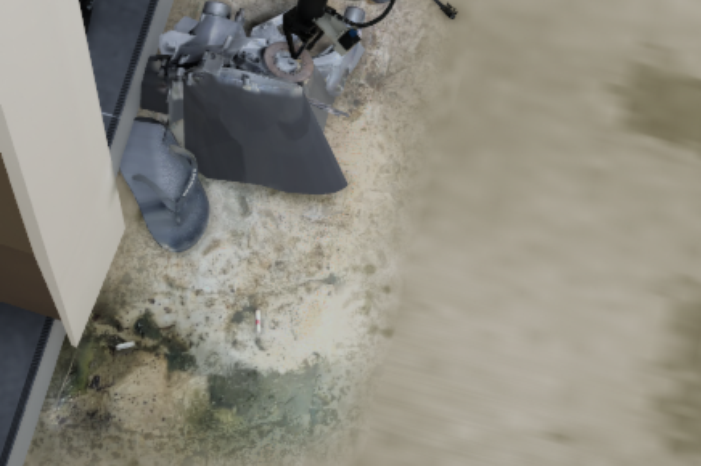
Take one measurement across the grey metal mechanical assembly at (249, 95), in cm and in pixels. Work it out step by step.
Actual size ≈ 42.1 cm
Endpoints: (143, 76), (347, 113)
Apparent size = sqrt((347 - 143)^2 + (113 - 76)^2) = 207 px
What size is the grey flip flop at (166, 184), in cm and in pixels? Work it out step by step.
Actual size ≈ 29.5 cm
Endpoints: (135, 117), (195, 243)
Apparent size = sqrt((195 - 135)^2 + (243 - 117)^2) = 140 px
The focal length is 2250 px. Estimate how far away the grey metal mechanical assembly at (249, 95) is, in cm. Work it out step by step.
Distance from the camera = focal length * actual size / apparent size = 2250 * 42.1 / 207 = 457.6 cm
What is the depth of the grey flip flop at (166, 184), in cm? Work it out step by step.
Distance from the camera = focal length * actual size / apparent size = 2250 * 29.5 / 140 = 474.1 cm
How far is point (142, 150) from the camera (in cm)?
451.9
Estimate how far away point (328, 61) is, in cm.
456.4
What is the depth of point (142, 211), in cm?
447.0
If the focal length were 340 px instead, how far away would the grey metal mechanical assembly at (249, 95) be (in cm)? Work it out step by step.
Distance from the camera = focal length * actual size / apparent size = 340 * 42.1 / 207 = 69.1 cm
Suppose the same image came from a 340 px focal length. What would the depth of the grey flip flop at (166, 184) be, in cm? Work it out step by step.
Distance from the camera = focal length * actual size / apparent size = 340 * 29.5 / 140 = 71.6 cm
